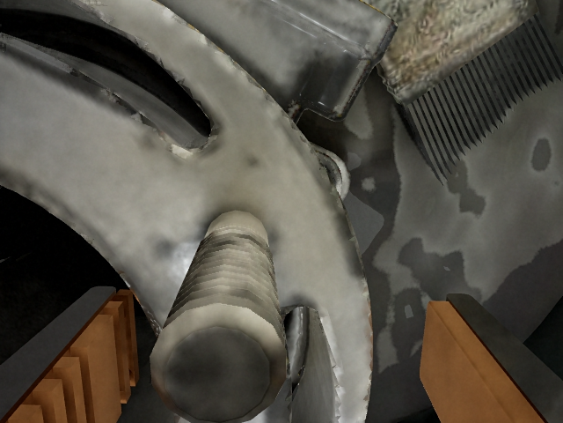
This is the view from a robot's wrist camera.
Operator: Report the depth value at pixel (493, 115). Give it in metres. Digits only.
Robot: 0.134
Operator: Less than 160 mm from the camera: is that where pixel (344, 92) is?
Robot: Yes
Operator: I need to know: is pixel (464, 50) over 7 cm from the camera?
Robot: Yes
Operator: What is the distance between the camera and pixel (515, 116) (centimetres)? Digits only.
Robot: 13.5
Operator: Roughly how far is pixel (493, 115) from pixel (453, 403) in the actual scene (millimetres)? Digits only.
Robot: 105
